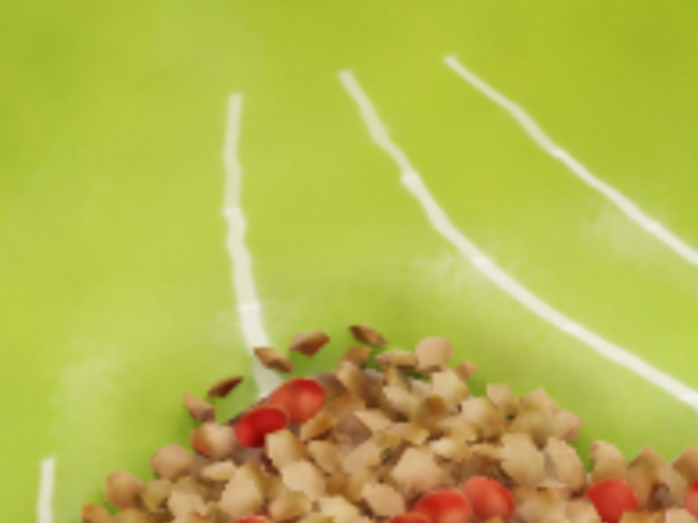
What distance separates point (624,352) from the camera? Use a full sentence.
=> The camera sees point (624,352) at a depth of 15 in.
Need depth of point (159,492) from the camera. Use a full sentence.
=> Point (159,492) sits 14 in from the camera.
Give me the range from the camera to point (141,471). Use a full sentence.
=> From the viewpoint of this photo, point (141,471) is 14 in away.
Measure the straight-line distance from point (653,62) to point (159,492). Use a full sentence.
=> The direct distance between point (653,62) and point (159,492) works out to 3 in.
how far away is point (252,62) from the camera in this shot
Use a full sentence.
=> The distance between the camera and point (252,62) comes out to 15 in.
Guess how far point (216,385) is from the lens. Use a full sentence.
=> The distance between the camera and point (216,385) comes out to 14 in.
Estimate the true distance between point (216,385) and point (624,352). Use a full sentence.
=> The distance of point (216,385) from point (624,352) is about 2 in.
